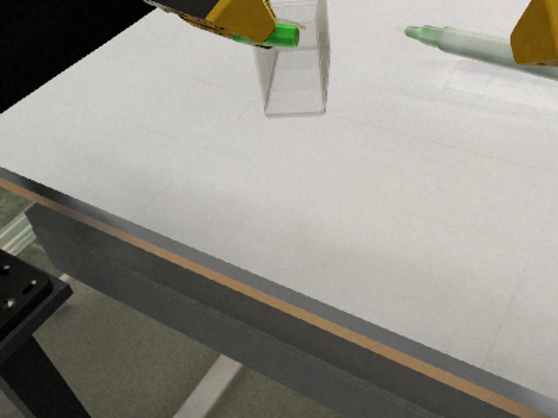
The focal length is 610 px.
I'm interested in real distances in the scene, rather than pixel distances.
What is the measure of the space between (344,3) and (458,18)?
144mm

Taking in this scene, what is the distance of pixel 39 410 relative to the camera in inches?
24.19

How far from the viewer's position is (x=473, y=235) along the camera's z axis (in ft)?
1.497

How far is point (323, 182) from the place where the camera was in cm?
52.1

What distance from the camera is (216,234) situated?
49.4 cm

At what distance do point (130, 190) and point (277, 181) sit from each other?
0.133 metres

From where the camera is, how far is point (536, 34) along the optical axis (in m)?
0.257

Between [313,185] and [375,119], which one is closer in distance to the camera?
[313,185]

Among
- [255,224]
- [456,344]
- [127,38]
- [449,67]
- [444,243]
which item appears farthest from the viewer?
[127,38]

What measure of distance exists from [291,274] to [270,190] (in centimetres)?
9.6

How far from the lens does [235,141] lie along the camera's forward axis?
0.579 metres

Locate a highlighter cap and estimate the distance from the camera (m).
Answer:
(291,30), 0.359 m

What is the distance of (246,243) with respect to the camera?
0.482 meters

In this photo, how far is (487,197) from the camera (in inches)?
18.99

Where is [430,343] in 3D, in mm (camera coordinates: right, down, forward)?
(99, 88, 397)

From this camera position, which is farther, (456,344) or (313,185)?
(313,185)

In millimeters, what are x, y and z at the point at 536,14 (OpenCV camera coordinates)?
(110, -83, 255)

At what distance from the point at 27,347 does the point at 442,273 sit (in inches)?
15.28
